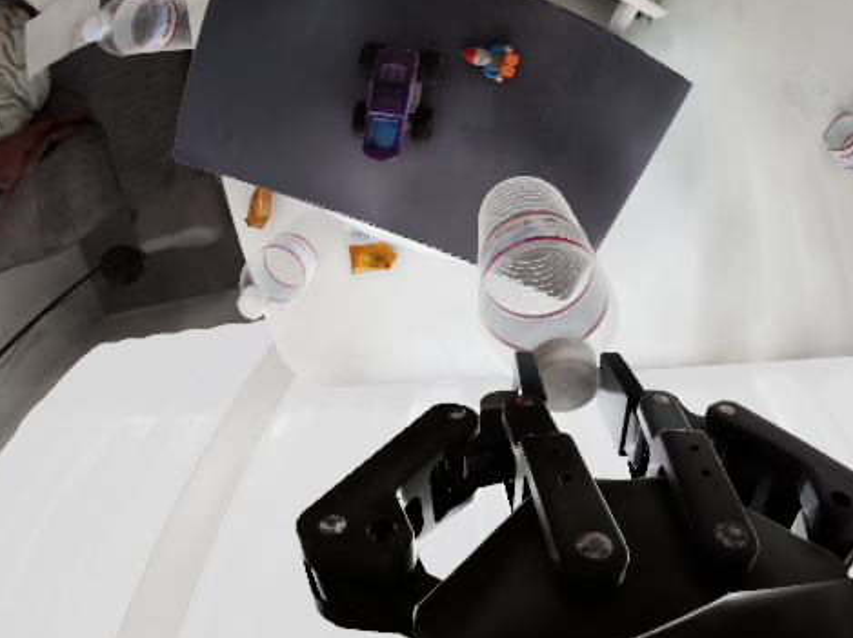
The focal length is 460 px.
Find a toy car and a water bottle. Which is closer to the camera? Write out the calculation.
Toy car: pixel (384, 129), depth ≈ 25.0 cm
Water bottle: pixel (524, 308), depth ≈ 17.7 cm
Compare the depths: 17.7 < 25.0
Closer: water bottle
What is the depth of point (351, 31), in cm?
24.6
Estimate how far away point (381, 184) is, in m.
0.313
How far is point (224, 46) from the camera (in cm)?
24.4
